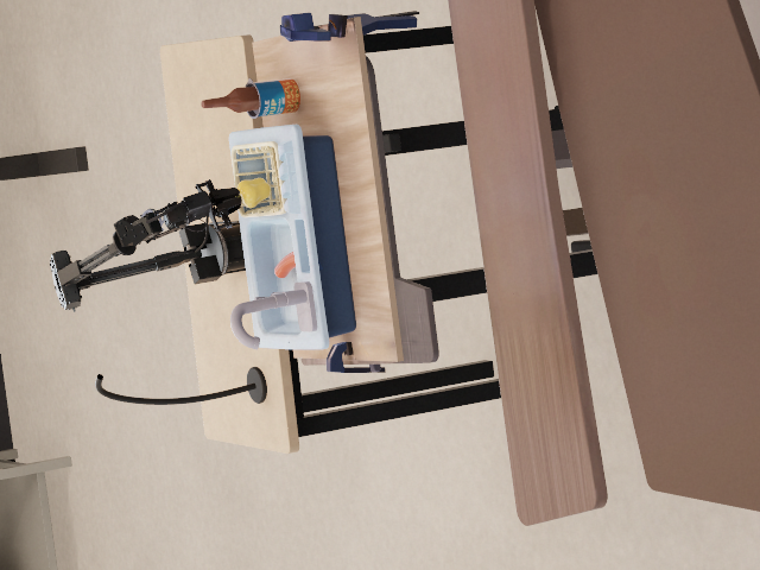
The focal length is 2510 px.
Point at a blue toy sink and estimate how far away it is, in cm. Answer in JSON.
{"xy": [309, 182], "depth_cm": 436.5}
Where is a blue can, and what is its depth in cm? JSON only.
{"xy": [271, 99], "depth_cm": 445.4}
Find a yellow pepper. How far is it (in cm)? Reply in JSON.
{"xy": [251, 195], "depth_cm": 449.9}
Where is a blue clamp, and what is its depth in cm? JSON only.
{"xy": [290, 24], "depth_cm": 432.8}
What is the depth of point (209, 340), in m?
5.029
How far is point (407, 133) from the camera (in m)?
4.464
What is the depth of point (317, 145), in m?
4.376
